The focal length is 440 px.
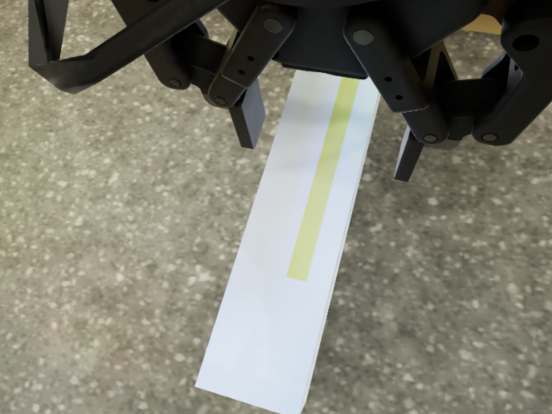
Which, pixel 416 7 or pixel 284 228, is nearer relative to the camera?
pixel 416 7

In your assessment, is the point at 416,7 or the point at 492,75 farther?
the point at 492,75

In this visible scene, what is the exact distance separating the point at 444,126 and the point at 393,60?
42 millimetres

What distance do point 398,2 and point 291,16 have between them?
0.029 meters

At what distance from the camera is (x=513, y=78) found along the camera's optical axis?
13.8cm

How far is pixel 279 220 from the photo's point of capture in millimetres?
183

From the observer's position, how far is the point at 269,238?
0.181 m

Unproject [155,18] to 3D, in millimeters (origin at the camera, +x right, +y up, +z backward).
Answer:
(-14, 22, -53)

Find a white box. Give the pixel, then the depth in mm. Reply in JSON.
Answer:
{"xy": [296, 283], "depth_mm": 173}

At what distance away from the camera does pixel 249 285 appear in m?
0.174

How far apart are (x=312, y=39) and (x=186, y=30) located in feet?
0.223

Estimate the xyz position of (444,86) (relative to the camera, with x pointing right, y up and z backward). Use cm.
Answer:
(6.1, 4.3, -16.7)

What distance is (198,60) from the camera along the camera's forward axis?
0.584 feet

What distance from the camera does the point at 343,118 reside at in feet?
0.654

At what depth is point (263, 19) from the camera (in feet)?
0.422

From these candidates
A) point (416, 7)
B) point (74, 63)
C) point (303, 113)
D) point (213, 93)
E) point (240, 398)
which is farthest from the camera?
point (303, 113)

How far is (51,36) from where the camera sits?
0.078 metres

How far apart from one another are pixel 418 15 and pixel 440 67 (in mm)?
49
